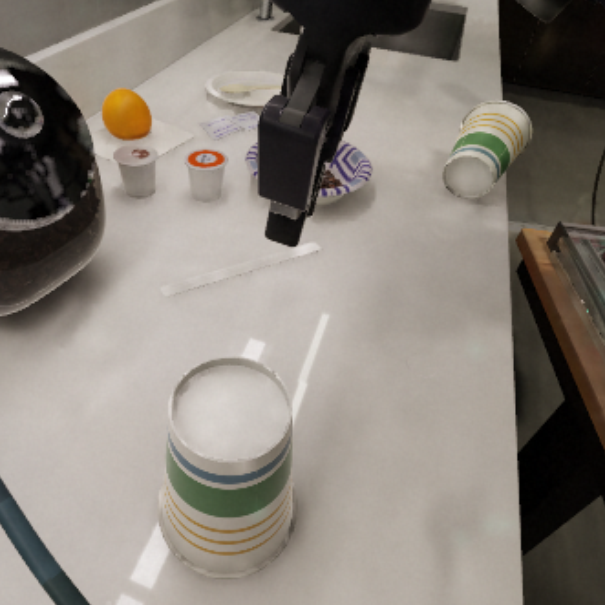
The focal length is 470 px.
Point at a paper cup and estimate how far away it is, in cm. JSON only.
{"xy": [472, 161], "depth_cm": 55.9}
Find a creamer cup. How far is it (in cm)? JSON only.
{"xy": [136, 183], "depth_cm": 53.5}
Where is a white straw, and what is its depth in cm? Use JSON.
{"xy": [233, 269], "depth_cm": 46.6}
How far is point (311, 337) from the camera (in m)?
0.413
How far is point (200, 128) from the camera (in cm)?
69.1
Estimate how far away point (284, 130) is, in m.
0.198
